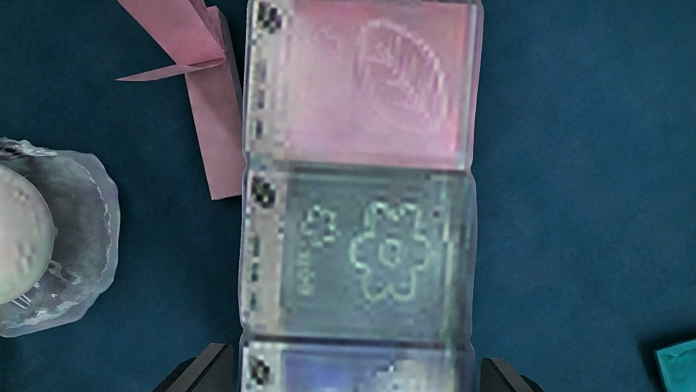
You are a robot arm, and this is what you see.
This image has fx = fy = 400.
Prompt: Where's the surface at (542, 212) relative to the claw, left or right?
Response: Right.

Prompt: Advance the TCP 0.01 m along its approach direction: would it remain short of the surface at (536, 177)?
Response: Yes.

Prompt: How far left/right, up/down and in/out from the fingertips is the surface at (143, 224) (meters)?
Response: Left 0.093 m, up 0.049 m, forward 0.031 m.

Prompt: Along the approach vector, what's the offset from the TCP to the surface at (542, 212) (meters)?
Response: 0.028 m.

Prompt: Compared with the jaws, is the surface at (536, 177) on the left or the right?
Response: Right.

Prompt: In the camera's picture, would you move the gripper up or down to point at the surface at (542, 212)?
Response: Up.

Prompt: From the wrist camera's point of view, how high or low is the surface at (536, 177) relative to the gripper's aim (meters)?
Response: Up 0.069 m.

